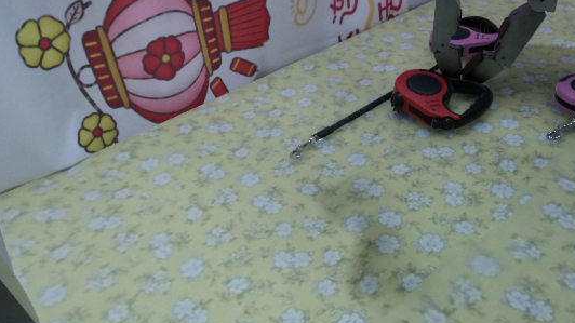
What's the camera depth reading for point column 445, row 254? It's about 447 millimeters away.
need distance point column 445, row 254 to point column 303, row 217 It's about 148 millimeters.
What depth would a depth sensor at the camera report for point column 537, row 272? Roughly 421 millimeters.
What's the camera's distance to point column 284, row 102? Roughly 684 millimeters.
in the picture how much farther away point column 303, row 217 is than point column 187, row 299 Point column 303, row 217 is farther by 66 millimeters.
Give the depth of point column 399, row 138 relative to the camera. 590 millimeters from the camera.
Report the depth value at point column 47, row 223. Roughly 535 millimeters from the viewpoint.
